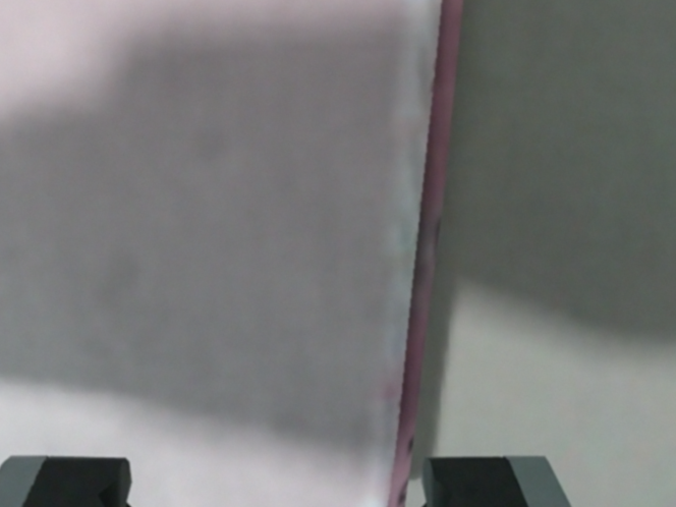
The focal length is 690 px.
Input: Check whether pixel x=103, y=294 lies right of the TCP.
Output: No
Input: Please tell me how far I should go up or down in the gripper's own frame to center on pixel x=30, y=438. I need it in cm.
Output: 1.8 centimeters down
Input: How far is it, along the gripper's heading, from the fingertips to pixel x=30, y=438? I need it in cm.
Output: 3.1 centimeters
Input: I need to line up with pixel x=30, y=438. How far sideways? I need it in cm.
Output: 4.5 centimeters to the left
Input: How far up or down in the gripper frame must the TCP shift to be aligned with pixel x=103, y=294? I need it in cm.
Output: 1.2 centimeters up
